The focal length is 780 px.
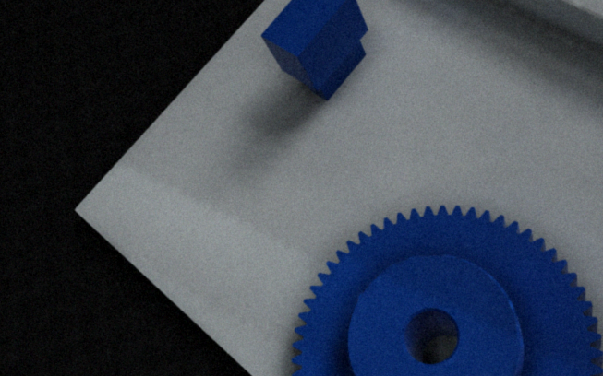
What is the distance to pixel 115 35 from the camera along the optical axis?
245mm

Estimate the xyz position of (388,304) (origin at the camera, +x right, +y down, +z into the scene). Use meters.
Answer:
(0.017, 0.023, 0.155)

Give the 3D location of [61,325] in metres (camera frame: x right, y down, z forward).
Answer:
(-0.062, 0.036, 0.207)

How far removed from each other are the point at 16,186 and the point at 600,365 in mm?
165

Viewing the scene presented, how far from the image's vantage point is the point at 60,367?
0.663 ft

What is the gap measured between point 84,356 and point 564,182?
0.125 meters

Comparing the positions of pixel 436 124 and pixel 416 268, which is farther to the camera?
pixel 436 124

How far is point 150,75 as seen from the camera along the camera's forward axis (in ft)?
0.767

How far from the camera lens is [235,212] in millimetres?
198

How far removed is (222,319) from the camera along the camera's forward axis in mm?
187

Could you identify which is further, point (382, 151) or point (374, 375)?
point (382, 151)

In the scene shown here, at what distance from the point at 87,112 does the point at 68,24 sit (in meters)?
0.037

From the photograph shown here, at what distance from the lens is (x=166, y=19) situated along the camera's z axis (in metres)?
0.241

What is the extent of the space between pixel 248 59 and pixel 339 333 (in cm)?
8.6

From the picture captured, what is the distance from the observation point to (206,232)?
0.651 feet

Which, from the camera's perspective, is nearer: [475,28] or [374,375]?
[374,375]

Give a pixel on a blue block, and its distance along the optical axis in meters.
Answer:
(332, 52), 0.190 meters

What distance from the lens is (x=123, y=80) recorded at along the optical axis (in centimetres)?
23.6
